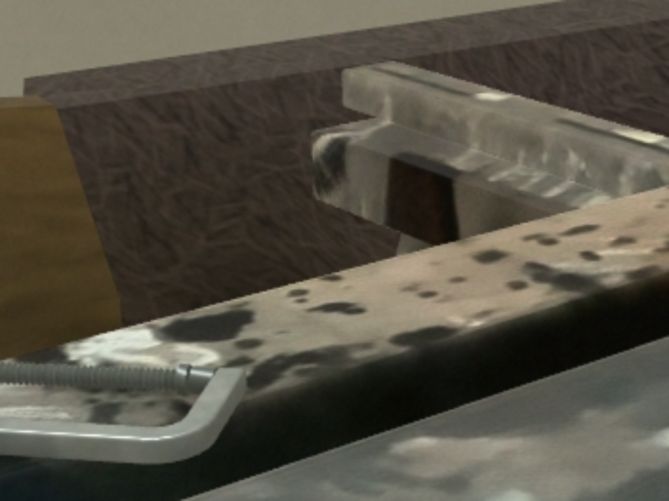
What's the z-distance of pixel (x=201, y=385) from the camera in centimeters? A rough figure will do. 51 cm
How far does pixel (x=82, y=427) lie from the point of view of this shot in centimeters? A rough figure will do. 47 cm
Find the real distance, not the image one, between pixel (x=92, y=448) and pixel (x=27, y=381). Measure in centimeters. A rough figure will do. 6 cm
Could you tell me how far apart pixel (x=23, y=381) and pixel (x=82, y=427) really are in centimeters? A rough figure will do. 5 cm
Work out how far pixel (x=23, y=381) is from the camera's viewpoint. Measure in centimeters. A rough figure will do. 52 cm
